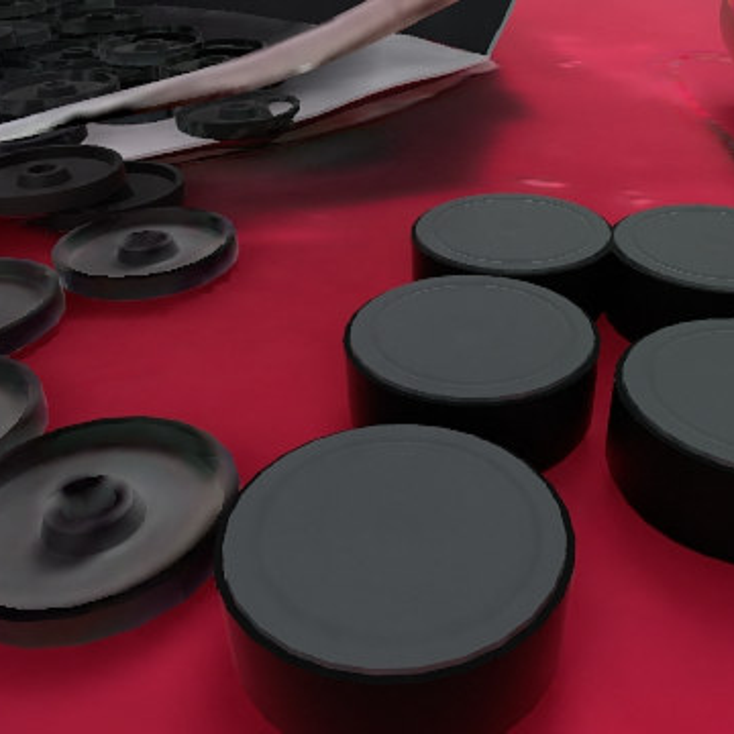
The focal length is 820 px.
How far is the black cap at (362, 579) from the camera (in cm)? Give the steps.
True span ≈ 3.3 cm
Edges: (214, 579), (572, 579)
Apparent span = 572 − 214 = 358 px
Distance from the camera = focal length × true span ÷ apparent span = 820 × 3.3 ÷ 358 = 7.6 cm
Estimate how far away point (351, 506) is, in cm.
8.2
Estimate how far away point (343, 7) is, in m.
0.351
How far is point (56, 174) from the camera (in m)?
0.179
